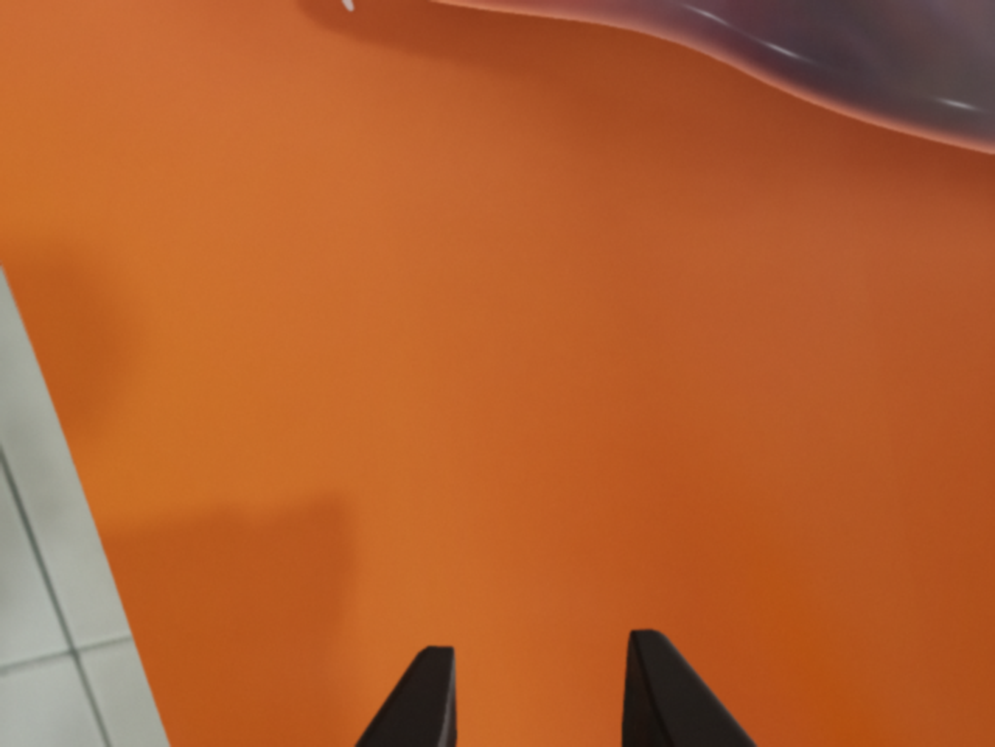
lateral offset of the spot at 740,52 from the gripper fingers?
Right by 2.9cm.
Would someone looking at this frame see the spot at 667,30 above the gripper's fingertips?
Yes.
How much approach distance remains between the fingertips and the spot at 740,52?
8.2cm.
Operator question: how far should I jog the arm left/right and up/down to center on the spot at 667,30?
Right by 1.8cm, then up by 4.4cm.
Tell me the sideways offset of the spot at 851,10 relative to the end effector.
Right by 4.3cm.
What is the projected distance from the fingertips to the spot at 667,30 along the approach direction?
8.2cm.
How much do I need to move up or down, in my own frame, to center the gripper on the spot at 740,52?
Up by 4.1cm.
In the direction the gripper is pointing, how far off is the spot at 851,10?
8.1cm.
